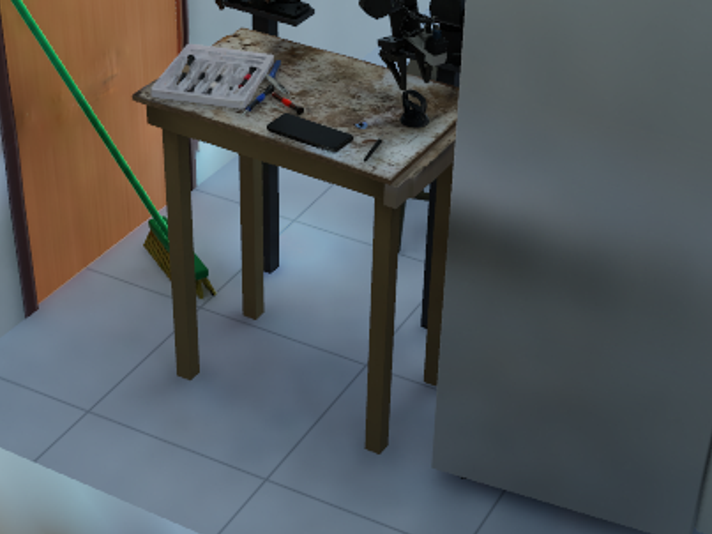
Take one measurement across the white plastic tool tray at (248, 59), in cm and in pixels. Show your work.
Actual span ≈ 19.5 cm
Edges: (166, 69), (261, 82)
Apparent span = √((261 - 166)² + (82 - 69)²) = 96 px
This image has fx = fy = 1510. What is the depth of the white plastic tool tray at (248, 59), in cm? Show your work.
Distance = focal length × actual span / apparent span = 1510 × 19.5 / 96 = 306.7 cm
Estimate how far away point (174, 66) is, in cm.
303.4
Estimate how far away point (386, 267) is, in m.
2.93
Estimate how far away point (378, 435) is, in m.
3.20
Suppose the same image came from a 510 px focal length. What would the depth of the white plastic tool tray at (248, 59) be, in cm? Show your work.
Distance = focal length × actual span / apparent span = 510 × 19.5 / 96 = 103.6 cm
